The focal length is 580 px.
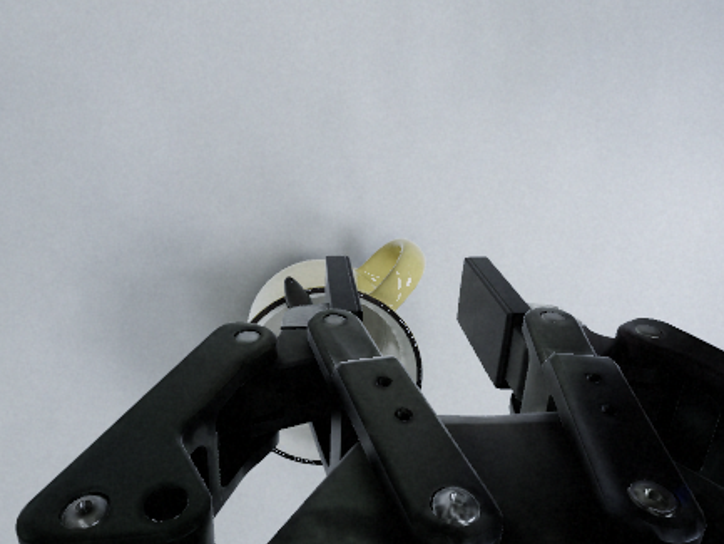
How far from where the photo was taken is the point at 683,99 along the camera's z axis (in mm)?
363

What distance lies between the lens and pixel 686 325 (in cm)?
40.2

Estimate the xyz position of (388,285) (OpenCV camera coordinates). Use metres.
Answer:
(0.013, 0.007, 0.291)

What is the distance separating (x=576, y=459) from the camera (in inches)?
3.48

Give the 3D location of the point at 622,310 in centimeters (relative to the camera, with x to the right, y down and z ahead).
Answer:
(17.4, 2.5, 39.4)

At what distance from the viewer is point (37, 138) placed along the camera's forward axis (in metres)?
0.323

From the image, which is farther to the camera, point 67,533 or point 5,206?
point 5,206

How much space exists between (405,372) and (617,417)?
0.109 feet

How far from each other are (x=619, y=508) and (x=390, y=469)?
0.094 feet

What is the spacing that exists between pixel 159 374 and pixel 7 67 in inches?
7.88

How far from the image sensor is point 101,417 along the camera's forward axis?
1.212ft

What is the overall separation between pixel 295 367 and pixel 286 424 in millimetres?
14

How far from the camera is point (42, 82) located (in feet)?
1.038

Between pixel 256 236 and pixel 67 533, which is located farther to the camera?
pixel 256 236

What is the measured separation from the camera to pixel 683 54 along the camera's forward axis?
356mm

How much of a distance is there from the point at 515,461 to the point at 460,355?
11.95 inches

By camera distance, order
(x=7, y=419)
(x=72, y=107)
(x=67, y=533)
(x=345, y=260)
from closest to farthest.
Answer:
1. (x=67, y=533)
2. (x=345, y=260)
3. (x=72, y=107)
4. (x=7, y=419)

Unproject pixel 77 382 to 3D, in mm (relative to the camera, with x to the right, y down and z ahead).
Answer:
(-182, 70, 362)

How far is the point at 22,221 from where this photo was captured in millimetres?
334

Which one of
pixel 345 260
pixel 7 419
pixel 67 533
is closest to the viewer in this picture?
pixel 67 533

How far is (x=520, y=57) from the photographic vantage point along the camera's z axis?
345mm

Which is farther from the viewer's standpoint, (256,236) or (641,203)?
(641,203)

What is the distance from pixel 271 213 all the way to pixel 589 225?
20.3 centimetres
